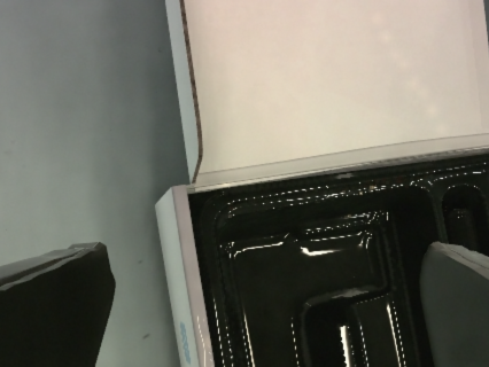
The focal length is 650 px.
Q1. gripper axis vs pixel <250, 103>: inside 3 centimeters?
A1. no

Q2. Determine if the end effector, advanced 26 centimeters along its pointing direction, would still be short of pixel <258, 141>.
A2. no

Q3. tool tip to pixel <349, 321>, distance please
In centimeters, please. Leave out the unit.
A3. 20.2

Q4. Looking at the image, how far left or right of the fingertips is pixel <258, 141> (centimeters)? Leave out the unit. Positive means right.
A4. -0.8

Q5. Let me know the depth of pixel <250, 103>. In centimeters, please. Leave out the unit.
A5. 25.7

